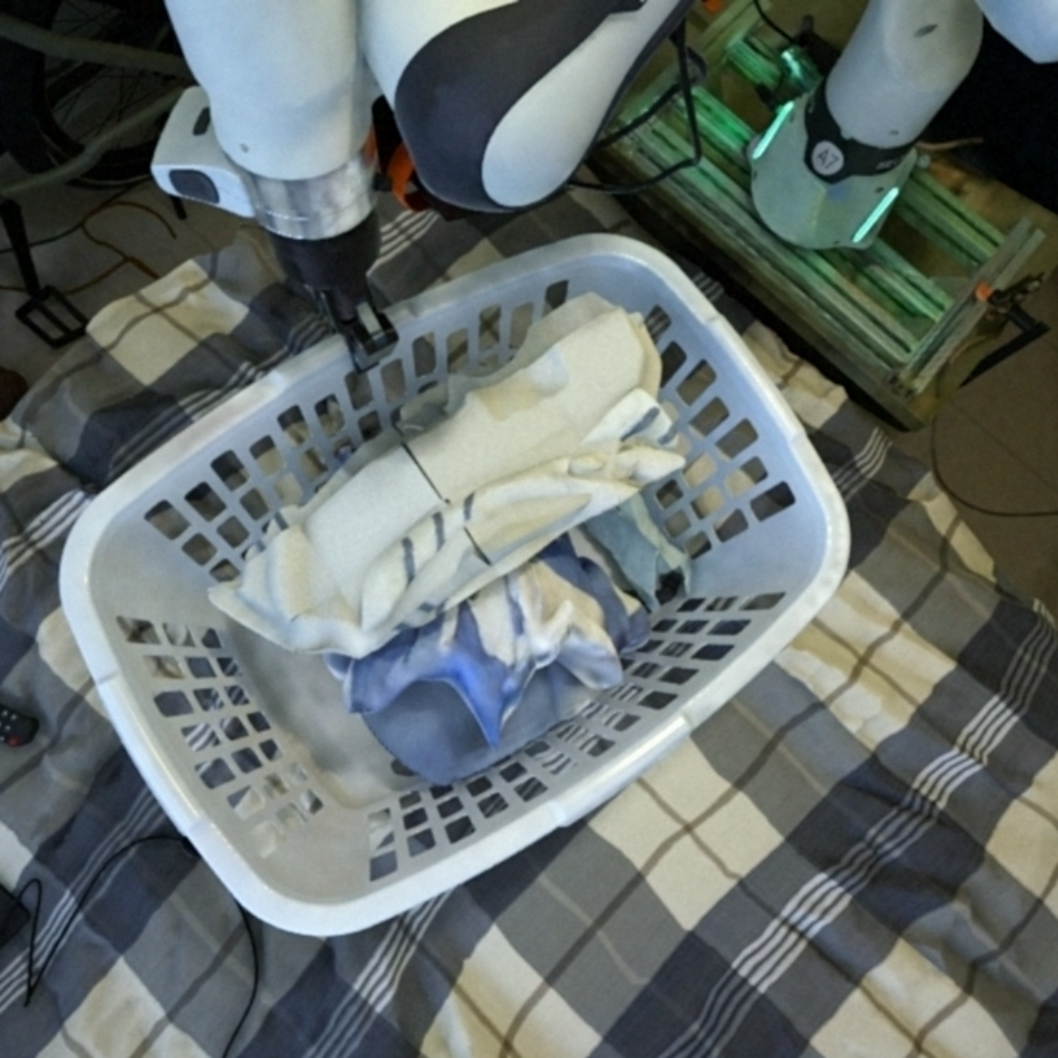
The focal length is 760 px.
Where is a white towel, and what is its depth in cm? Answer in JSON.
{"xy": [484, 474], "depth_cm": 58.8}
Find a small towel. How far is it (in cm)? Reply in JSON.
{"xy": [655, 551], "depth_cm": 82.1}
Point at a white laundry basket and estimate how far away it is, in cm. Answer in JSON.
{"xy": [164, 580], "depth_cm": 68.0}
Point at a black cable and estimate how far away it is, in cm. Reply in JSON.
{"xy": [194, 853], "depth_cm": 76.5}
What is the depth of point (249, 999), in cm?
76.8
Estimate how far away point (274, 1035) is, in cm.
76.5
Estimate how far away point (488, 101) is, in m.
0.330
